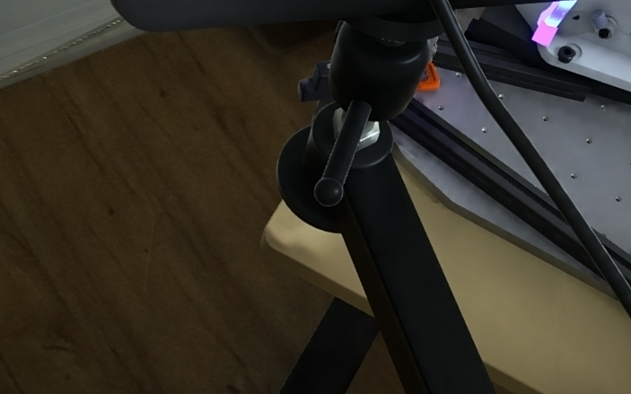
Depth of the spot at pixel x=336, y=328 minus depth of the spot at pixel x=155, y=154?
-0.25 metres

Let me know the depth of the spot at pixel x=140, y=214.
1.68 metres

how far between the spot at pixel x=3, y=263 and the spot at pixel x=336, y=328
0.50 metres

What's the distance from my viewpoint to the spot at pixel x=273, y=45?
1.88 metres

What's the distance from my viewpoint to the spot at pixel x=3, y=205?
1.65 metres

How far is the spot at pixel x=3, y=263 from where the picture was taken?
1.60 metres

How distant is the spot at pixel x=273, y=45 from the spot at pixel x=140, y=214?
0.40 metres

